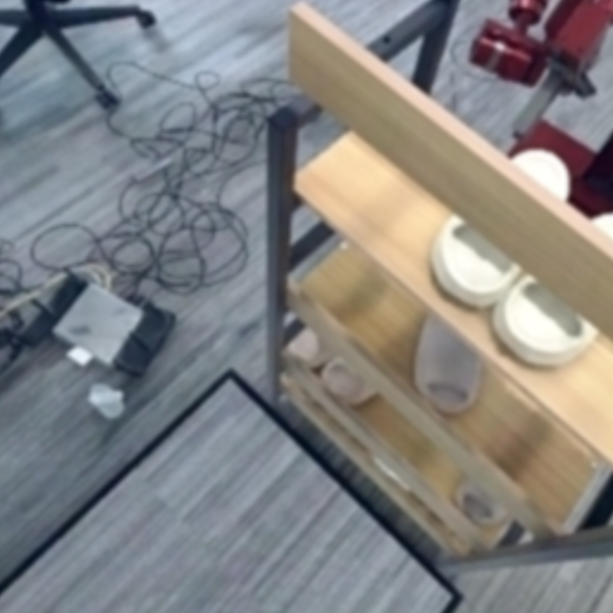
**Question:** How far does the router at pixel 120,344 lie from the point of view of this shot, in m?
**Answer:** 1.81

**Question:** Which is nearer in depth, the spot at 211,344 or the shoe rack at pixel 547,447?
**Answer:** shoe rack at pixel 547,447

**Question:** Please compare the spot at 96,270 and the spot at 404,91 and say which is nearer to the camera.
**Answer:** spot at 404,91

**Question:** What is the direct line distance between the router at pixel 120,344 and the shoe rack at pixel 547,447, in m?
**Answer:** 1.14

